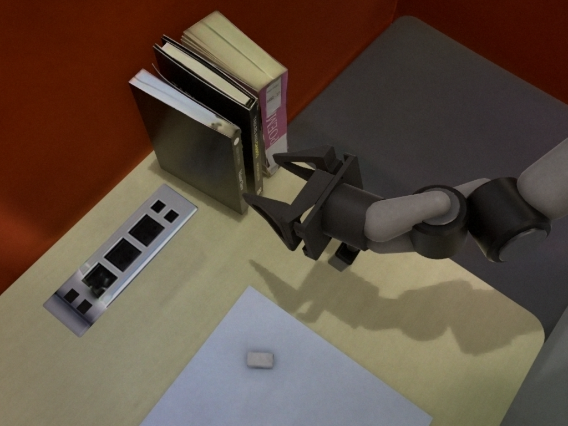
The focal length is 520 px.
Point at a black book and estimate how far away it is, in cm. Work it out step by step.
Pixel: (179, 147)
Endpoints: (134, 99), (246, 182)
Size in pixels = sqrt((246 - 134)^2 + (182 - 99)^2) = 139 px
Real size ≈ 16.7 cm
Distance = focal length * real size / size in pixels = 520 * 16.7 / 139 = 62.5 cm
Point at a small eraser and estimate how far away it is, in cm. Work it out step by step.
Pixel: (268, 359)
Endpoints: (246, 359), (273, 360)
Size in pixels = sqrt((273 - 246)^2 + (360 - 359)^2) = 27 px
Real size ≈ 3.3 cm
Distance = focal length * real size / size in pixels = 520 * 3.3 / 27 = 63.6 cm
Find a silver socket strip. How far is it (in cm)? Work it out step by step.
Pixel: (98, 279)
Endpoints: (61, 321), (180, 194)
Size in pixels = sqrt((180 - 61)^2 + (321 - 194)^2) = 174 px
Real size ≈ 23.0 cm
Distance = focal length * real size / size in pixels = 520 * 23.0 / 174 = 68.7 cm
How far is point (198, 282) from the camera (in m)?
0.70
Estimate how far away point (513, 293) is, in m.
1.00
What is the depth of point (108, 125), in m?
0.68
